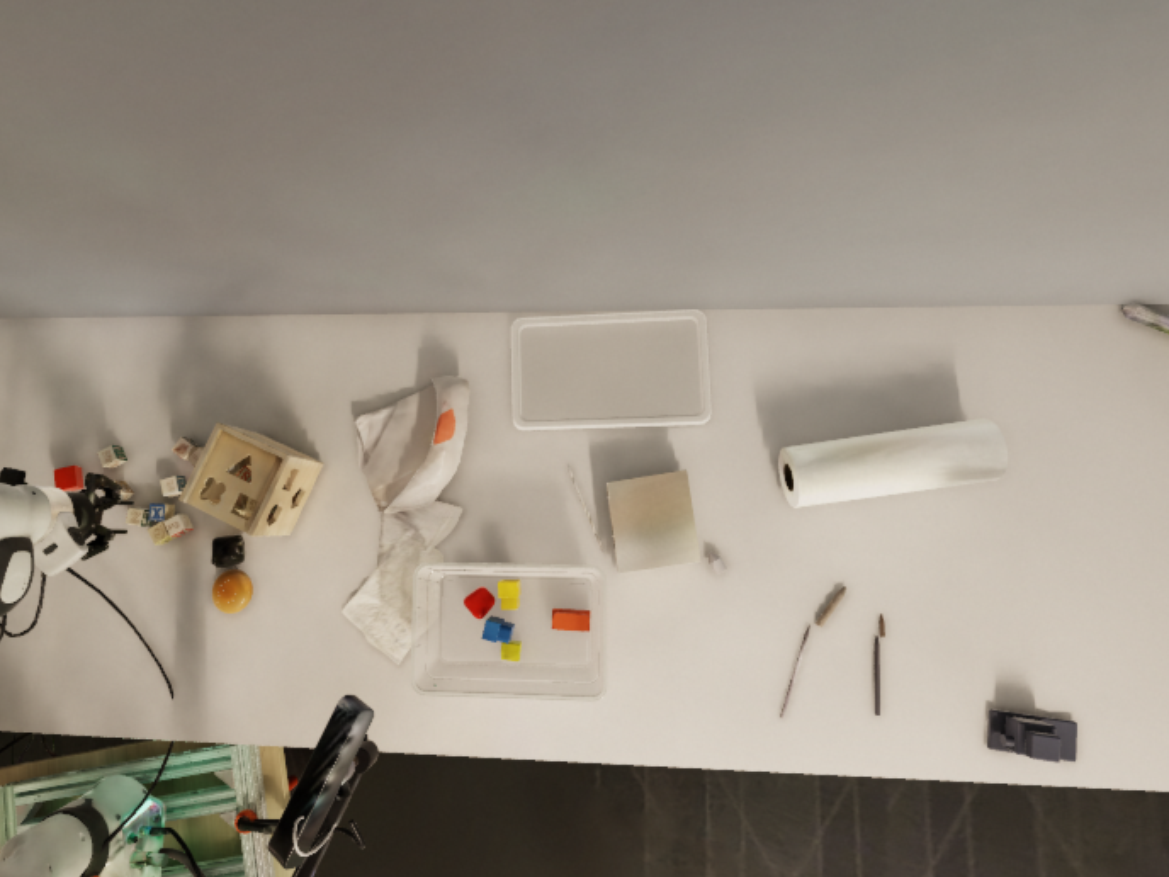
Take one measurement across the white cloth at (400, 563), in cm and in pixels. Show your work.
True size ≈ 24.9 cm
Edges: (370, 644), (422, 506)
Size in pixels = √((422 − 370)² + (644 − 506)²) = 147 px
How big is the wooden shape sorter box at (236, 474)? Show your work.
True size ≈ 19.2 cm
Edges: (200, 456), (302, 507)
Size in pixels = √((302 − 200)² + (507 − 456)²) = 114 px
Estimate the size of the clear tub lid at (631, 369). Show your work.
True size ≈ 33.8 cm
Edges: (511, 375), (708, 366)
Size in pixels = √((708 − 511)² + (375 − 366)²) = 197 px
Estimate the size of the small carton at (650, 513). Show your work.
True size ≈ 14.7 cm
Edges: (645, 476), (659, 567)
Size in pixels = √((659 − 645)² + (567 − 476)²) = 92 px
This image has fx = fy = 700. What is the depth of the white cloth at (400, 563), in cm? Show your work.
Distance from the camera = focal length × true size ÷ size in pixels = 700 × 24.9 ÷ 147 = 118.6 cm
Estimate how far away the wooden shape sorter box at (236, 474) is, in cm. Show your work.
Distance from the camera = focal length × true size ÷ size in pixels = 700 × 19.2 ÷ 114 = 117.9 cm
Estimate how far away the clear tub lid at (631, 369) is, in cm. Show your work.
Distance from the camera = focal length × true size ÷ size in pixels = 700 × 33.8 ÷ 197 = 120.1 cm
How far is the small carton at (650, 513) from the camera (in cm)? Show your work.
Distance from the camera = focal length × true size ÷ size in pixels = 700 × 14.7 ÷ 92 = 111.8 cm
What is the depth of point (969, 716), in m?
1.101
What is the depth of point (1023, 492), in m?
1.135
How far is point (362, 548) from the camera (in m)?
1.232
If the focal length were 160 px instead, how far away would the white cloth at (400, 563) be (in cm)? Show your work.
Distance from the camera = focal length × true size ÷ size in pixels = 160 × 24.9 ÷ 147 = 27.1 cm
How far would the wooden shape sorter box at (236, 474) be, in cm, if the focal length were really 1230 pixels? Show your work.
Distance from the camera = focal length × true size ÷ size in pixels = 1230 × 19.2 ÷ 114 = 207.2 cm
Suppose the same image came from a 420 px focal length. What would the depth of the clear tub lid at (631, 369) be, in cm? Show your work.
Distance from the camera = focal length × true size ÷ size in pixels = 420 × 33.8 ÷ 197 = 72.1 cm
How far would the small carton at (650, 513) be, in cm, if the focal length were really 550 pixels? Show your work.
Distance from the camera = focal length × true size ÷ size in pixels = 550 × 14.7 ÷ 92 = 87.9 cm
